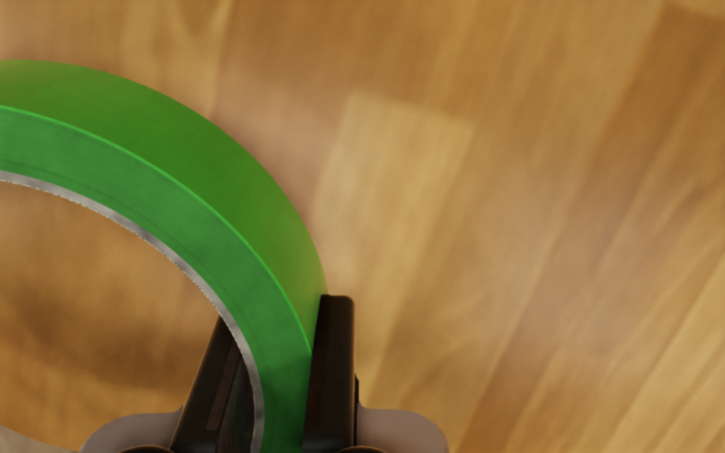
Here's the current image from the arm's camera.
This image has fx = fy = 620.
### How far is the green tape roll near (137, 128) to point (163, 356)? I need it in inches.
3 in

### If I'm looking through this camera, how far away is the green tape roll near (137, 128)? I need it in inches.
3 in

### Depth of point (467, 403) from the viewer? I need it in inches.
6 in

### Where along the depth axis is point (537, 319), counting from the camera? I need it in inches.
6 in

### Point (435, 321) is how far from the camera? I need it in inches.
6 in

